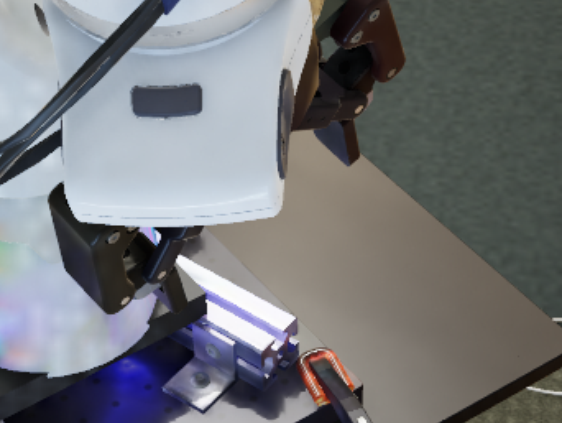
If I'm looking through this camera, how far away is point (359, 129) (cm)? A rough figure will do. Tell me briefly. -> 258 centimeters, roughly.
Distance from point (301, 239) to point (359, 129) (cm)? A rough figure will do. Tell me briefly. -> Straight line: 126 centimeters.
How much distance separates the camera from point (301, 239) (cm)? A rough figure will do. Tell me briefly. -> 134 centimeters.
